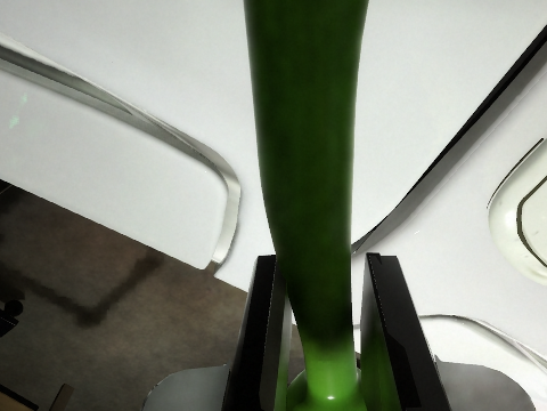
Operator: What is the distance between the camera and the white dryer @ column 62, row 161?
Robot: I'd say 0.274 m.
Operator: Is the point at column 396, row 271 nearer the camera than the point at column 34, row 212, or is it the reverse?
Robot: The point at column 396, row 271.
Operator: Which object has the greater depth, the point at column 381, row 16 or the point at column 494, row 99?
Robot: The point at column 494, row 99 lies farther out.
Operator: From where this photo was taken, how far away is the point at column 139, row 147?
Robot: Somewhere near 0.244 m.
